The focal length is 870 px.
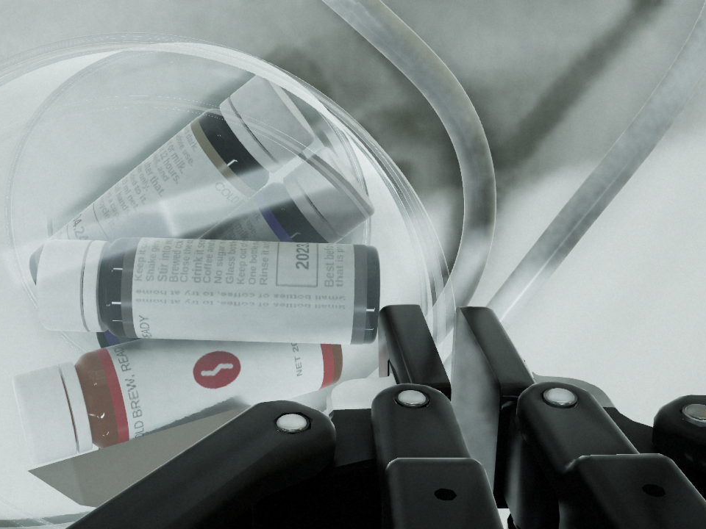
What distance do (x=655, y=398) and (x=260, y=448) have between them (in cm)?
18.7

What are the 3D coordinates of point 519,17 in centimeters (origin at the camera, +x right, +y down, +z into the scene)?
(4.3, -6.4, 22.6)

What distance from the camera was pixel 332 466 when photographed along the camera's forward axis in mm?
119

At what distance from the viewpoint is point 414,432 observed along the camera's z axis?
0.12m

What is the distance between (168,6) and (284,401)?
0.435ft

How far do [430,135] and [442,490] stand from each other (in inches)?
5.90

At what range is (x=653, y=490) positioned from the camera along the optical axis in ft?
0.33

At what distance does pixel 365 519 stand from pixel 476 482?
29 millimetres

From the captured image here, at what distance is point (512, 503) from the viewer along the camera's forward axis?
13.5cm

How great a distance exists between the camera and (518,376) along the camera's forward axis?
0.455 ft

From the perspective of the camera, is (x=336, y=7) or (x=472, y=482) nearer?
(x=472, y=482)

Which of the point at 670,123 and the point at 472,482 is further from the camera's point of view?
the point at 670,123

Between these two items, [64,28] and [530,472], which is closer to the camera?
[530,472]

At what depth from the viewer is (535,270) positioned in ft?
0.68

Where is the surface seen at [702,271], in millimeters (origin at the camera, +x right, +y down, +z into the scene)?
(100, 2, 254)

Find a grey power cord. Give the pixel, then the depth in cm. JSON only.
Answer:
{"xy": [601, 184], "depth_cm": 20.1}

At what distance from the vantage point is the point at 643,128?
199 millimetres

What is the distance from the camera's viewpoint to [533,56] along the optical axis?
23.0 cm
